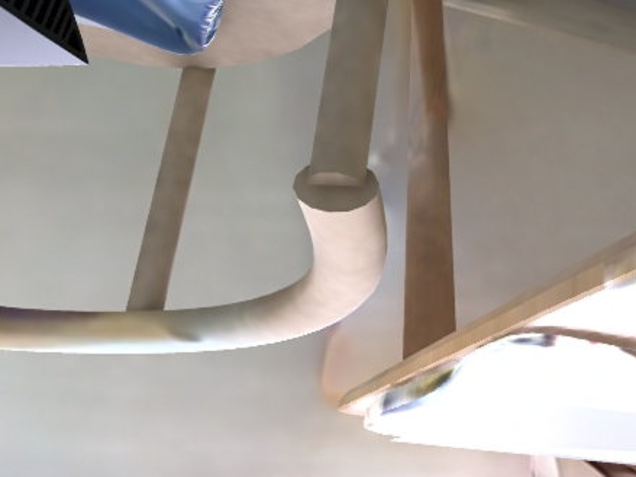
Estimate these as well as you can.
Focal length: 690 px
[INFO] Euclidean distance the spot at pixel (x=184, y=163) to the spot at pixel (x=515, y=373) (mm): 394
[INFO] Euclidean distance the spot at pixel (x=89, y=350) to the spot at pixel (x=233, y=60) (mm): 302
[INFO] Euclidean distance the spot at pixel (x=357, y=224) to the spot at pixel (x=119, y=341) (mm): 316
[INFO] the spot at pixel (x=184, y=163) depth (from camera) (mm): 669
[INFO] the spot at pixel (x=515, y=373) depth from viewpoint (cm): 39.6
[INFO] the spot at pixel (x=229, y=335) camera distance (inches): 22.7
